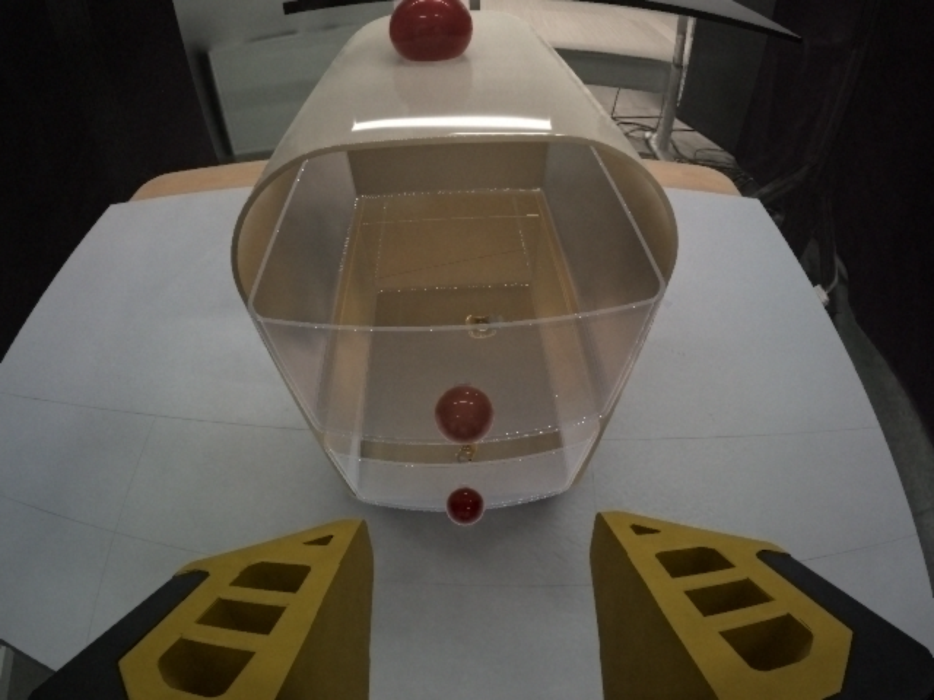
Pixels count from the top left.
Q1. Gripper-frame vertical error to the cream container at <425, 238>? Give it in mm.
A1. up: 22

Q2. How far am I from the spot at <64, 451>, measured at the fingertips? Give it in mm.
A2. 364

Q3. Sideways distance, fingertips to the cream container? Give it in mm.
A3. left: 24

Q4. With respect to the gripper, is the spot at <209, 471> located on the left or on the right?
A4. left

Q5. gripper has to go left to reach the spot at <94, 449>?
A5. Yes

Q6. Tell me how far into the scene the cream container sits, measured from the camera. Give it in mm.
A6. 246

